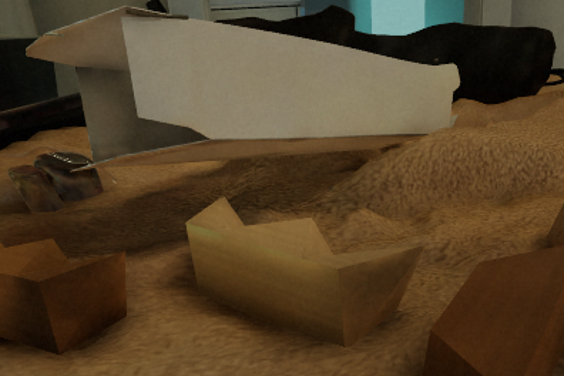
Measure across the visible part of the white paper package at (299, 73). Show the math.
Actual size ≈ 15.0 cm
Opposite edges: (79, 90), (427, 64)
Size in pixels = √((427 - 79)² + (90 - 64)²) = 349 px
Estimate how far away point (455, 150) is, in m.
0.227
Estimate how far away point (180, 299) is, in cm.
15.8
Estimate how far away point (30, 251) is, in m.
0.145
